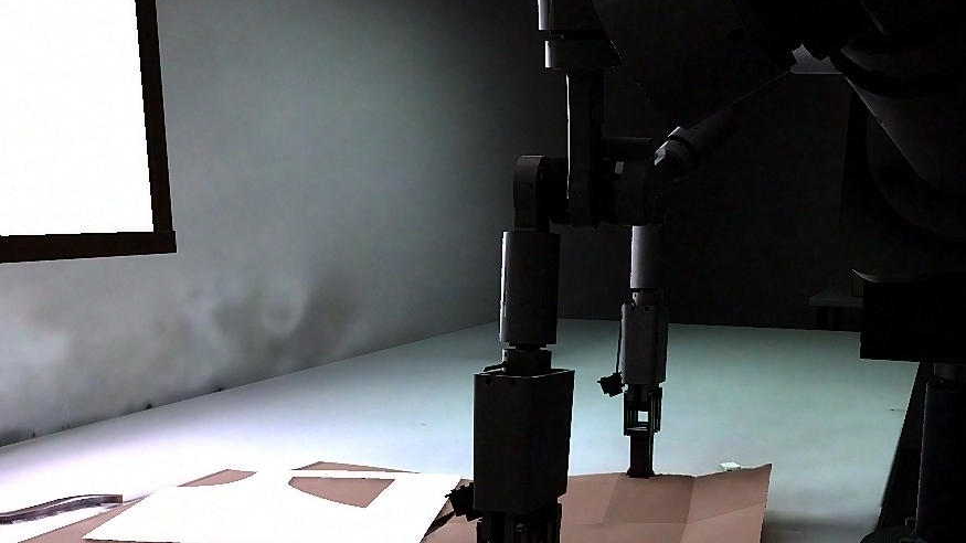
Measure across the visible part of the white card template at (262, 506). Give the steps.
Physical size ≈ 37.1 cm
Endpoints: (134, 504), (439, 511)
Size in pixels = √((439 − 134)² + (511 − 504)²) = 305 px
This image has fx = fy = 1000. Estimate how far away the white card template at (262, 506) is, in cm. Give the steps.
Distance from the camera = focal length × physical size / size in pixels = 1000 × 37.1 / 305 = 121.6 cm
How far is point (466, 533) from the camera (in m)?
1.11
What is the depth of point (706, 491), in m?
1.16
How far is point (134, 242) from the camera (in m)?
1.72
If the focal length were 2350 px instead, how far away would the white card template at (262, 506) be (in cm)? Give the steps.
Distance from the camera = focal length × physical size / size in pixels = 2350 × 37.1 / 305 = 285.9 cm
